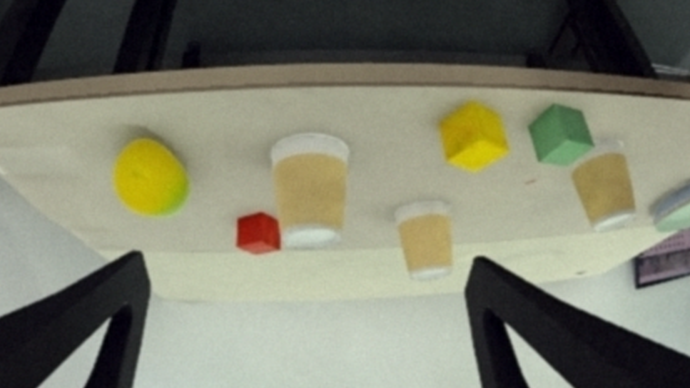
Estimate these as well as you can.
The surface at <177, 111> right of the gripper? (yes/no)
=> No.
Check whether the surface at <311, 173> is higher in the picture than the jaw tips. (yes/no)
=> Yes.
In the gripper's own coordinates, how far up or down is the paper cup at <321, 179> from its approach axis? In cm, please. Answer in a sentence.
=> Move the gripper 9.9cm down.
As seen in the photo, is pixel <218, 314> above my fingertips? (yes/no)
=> No.
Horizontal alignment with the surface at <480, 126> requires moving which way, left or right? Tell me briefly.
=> Right, as far as I can tell.
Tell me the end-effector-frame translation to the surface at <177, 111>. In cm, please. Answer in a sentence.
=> It's 10.7cm left, 3.9cm down and 23.1cm forward.
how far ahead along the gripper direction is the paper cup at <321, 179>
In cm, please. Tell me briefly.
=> 22.2cm ahead.
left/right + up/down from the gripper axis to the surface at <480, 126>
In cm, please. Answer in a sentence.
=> You'd move 12.8cm right and 4.7cm down.
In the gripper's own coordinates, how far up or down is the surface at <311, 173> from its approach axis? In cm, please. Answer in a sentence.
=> Shift 9.4cm down.
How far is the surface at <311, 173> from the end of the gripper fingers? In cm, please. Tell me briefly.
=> roughly 24.3cm
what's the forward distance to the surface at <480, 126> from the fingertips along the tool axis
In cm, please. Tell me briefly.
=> About 20.9cm along the axis.
